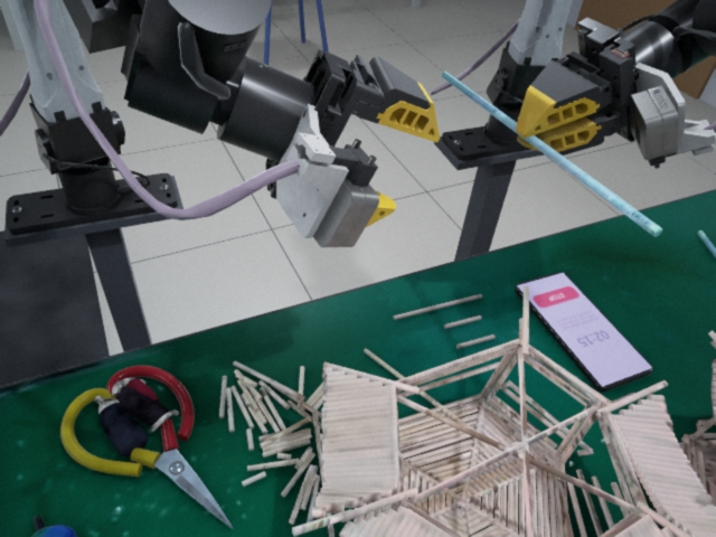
- Would you say the glue stick at (x=623, y=205) or the spot at (x=558, y=223) is farther from the camera?
- the spot at (x=558, y=223)
- Is the wooden stick model at (x=374, y=427) at less than 30 cm from the camera? True or false?
- false
- Would you say the phone at (x=606, y=342) lies more than 90 cm from where the camera is? True or false?
- false
- what is distance between the glue stick at (x=623, y=205) and the phone at (x=606, y=342)
- 26.9 cm
- what is distance of the spot at (x=432, y=386) to the camera
- 50.4 cm
- Give me the depth of the spot at (x=208, y=41).
- 28.2 cm
